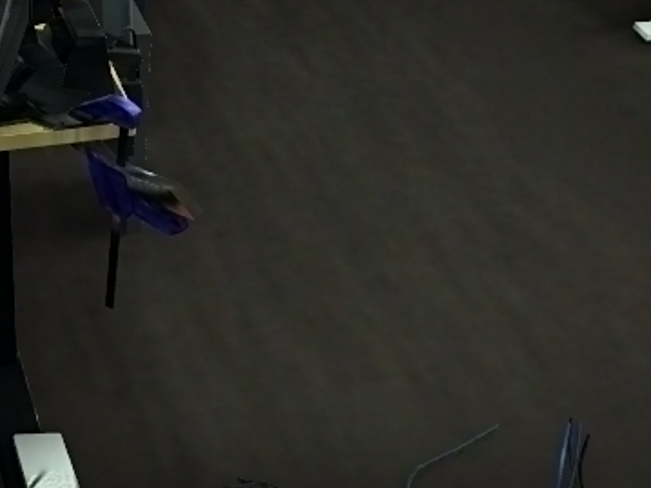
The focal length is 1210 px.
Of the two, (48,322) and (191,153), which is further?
(191,153)

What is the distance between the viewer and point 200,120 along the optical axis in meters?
2.83

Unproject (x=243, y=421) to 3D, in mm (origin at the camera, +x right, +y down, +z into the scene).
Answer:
(-142, 310, 2116)

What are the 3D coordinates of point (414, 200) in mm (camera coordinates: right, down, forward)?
(195, -96, 2696)

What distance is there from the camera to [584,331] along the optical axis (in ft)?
7.97

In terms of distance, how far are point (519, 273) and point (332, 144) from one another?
0.56 meters

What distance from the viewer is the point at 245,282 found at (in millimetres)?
2406

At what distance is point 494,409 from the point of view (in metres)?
2.23

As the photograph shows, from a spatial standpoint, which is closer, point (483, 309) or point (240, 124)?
point (483, 309)

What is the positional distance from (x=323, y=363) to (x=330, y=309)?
0.505 feet

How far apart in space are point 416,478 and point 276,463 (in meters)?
0.24

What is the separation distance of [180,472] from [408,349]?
1.760ft

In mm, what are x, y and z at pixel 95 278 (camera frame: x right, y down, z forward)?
(-451, 68, 2354)

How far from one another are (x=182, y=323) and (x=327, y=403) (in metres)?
0.32

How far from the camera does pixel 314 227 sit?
257.3 cm

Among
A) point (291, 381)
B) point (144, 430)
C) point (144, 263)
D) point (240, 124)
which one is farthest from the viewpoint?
point (240, 124)

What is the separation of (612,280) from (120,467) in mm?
1130

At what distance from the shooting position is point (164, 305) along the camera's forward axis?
2320 mm

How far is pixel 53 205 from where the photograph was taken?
2.51 metres

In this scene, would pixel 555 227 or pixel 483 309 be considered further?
pixel 555 227

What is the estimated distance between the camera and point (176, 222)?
142.7 centimetres

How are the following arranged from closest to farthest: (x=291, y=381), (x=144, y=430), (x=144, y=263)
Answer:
(x=144, y=430), (x=291, y=381), (x=144, y=263)

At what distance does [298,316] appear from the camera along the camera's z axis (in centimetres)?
234.8
